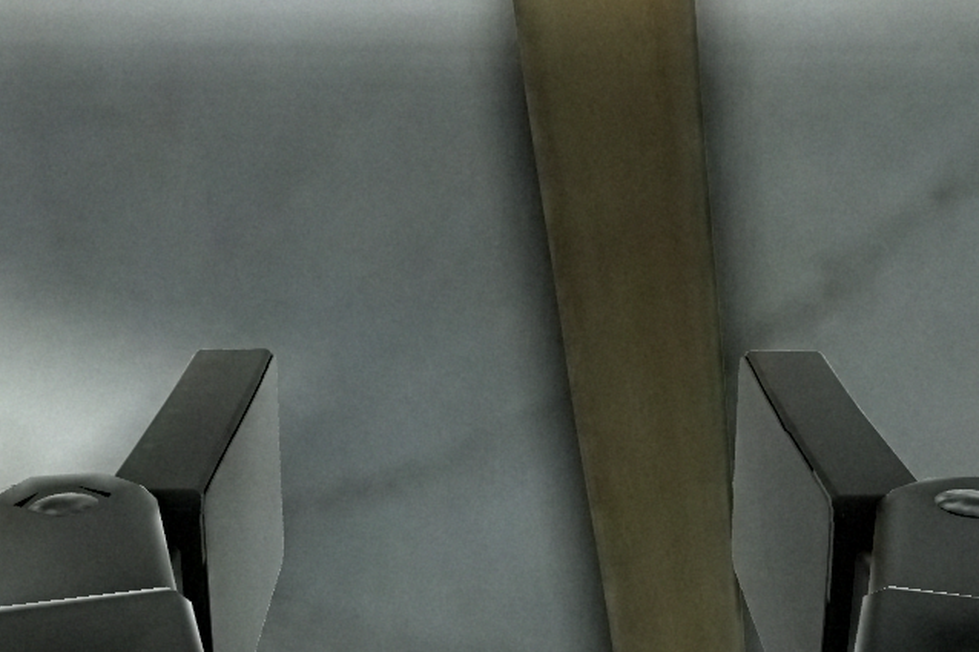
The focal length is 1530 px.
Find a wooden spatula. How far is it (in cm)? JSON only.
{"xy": [590, 28], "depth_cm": 19.9}
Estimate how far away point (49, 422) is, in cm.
22.0
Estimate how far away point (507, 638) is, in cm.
23.0
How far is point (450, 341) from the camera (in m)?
0.22
